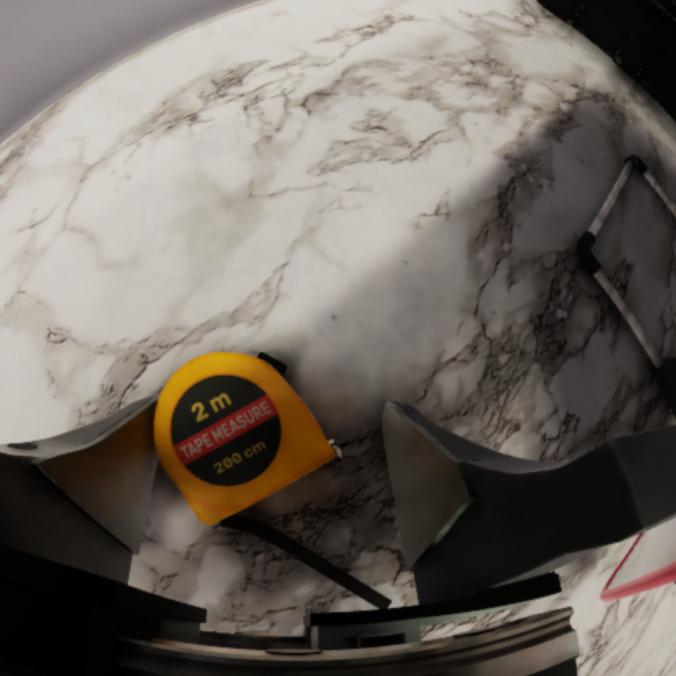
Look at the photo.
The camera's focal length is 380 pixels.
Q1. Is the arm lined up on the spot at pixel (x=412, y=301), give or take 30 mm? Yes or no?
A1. no

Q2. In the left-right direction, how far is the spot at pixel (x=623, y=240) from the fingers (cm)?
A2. Approximately 22.9 cm to the right.

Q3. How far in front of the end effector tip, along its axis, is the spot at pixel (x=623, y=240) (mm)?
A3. 98 mm in the pointing direction.

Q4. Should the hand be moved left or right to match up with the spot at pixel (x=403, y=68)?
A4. Looks like right.

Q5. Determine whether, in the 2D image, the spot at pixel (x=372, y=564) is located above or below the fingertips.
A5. The spot at pixel (x=372, y=564) appears below the fingertips in the 2D image.

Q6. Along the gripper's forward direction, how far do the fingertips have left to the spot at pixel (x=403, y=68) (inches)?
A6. Roughly 7.5 in.

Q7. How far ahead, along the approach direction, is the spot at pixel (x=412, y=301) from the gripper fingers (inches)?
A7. Roughly 1.9 in ahead of the tips.

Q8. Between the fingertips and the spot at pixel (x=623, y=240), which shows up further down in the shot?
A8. In the shot, the fingertips appear further down.

